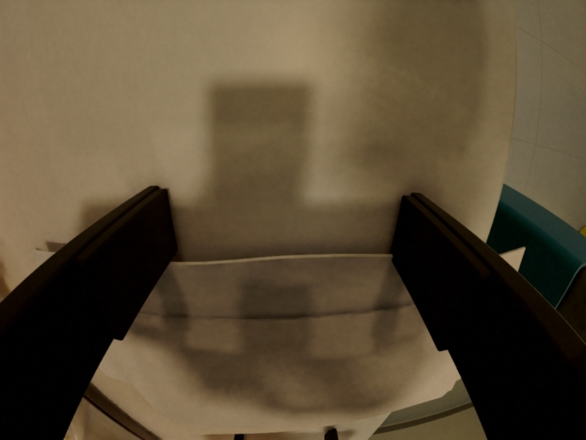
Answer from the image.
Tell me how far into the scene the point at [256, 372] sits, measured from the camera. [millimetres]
101

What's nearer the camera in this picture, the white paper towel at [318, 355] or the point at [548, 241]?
white paper towel at [318, 355]

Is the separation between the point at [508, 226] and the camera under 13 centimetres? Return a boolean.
False

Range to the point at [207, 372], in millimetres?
102

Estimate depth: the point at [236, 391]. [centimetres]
10.9

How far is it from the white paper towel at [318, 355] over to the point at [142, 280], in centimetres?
7.6

